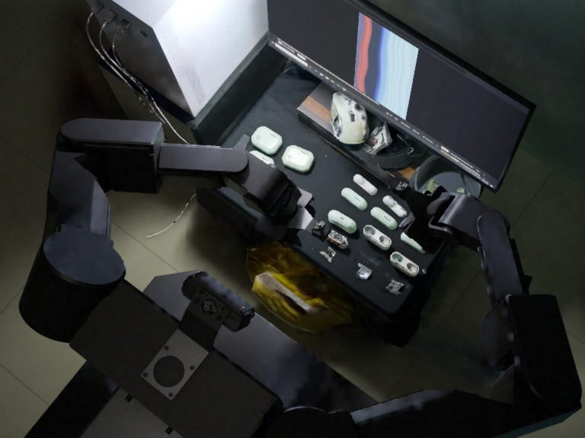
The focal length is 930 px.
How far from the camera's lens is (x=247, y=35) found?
71.43 inches

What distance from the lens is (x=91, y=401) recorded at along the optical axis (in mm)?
1783

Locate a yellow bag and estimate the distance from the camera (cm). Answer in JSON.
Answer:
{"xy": [296, 291], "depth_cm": 192.9}

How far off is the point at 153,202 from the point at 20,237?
318 mm

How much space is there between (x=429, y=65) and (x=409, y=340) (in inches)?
28.93

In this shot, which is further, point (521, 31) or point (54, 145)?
point (54, 145)

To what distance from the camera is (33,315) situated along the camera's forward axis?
1.256m

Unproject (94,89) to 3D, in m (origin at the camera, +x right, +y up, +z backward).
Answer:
(-0.482, 0.315, -2.270)

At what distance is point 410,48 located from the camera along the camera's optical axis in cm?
148.9

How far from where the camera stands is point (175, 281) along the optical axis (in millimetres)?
1848

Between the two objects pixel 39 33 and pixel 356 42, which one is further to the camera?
pixel 39 33

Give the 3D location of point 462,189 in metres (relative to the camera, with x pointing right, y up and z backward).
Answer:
(0.331, 0.057, -1.820)

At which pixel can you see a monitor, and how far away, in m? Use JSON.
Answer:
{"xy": [385, 49], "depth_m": 1.544}

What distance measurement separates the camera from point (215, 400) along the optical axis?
117.1 cm

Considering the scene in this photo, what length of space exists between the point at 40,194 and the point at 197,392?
115.3 centimetres

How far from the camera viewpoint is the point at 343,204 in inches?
72.58

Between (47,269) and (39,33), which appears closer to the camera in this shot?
(47,269)

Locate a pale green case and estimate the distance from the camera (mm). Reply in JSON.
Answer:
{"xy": [266, 138], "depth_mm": 1878}

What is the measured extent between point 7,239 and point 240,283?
554 millimetres

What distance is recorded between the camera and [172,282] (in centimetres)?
184.8
